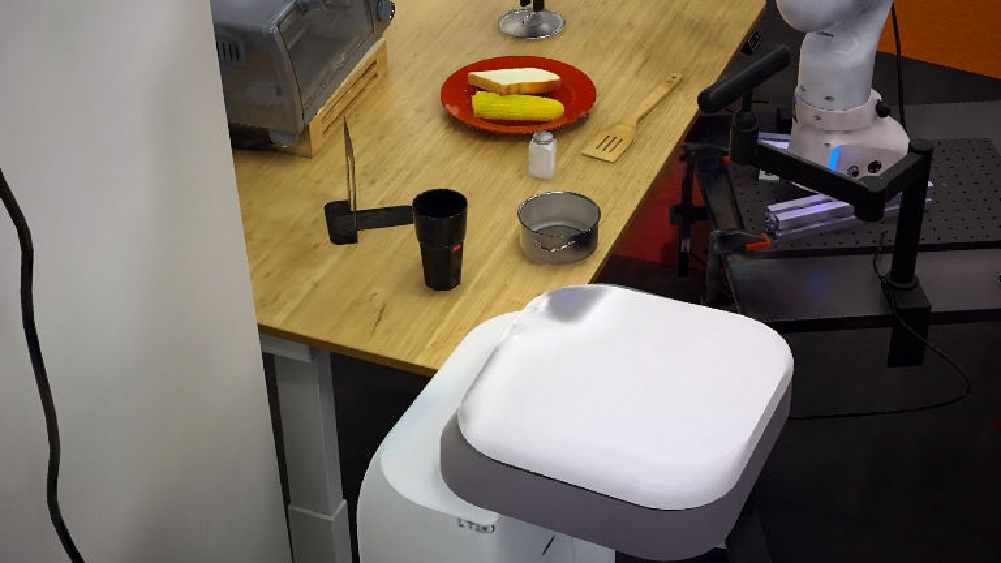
straight-line distance the silver lid at column 514, row 22 to the wooden slotted spatula at column 605, row 140 = 0.43 metres.
the silver pot at column 542, row 231 width estimate = 0.11 metres.
the small white bottle at column 538, row 160 depth from viewpoint = 2.65 metres.
the black cup at column 447, row 224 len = 0.14 metres.
